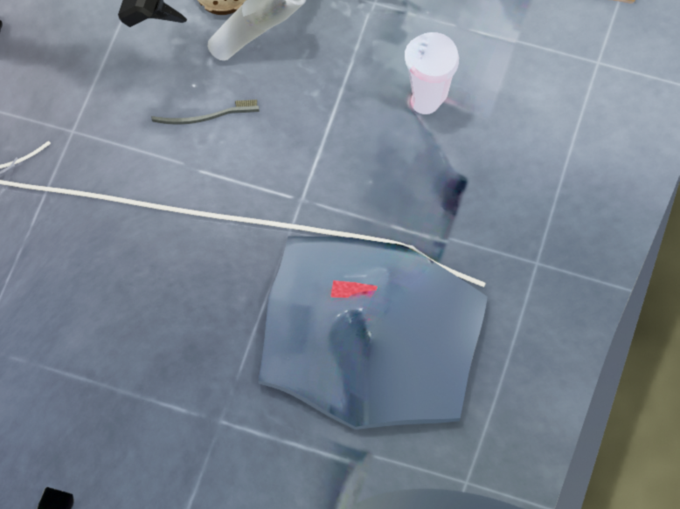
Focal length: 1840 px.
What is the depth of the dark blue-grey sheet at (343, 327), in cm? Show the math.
Actual size ≈ 31.5 cm
Edges: (267, 310), (472, 358)
Size in pixels = √((472 − 267)² + (358 − 310)²) = 211 px
Depth = focal length × actual size / size in pixels = 1840 × 31.5 / 211 = 274.7 cm
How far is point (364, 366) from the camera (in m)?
2.718
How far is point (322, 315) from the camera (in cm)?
277.2
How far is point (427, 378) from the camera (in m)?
2.721
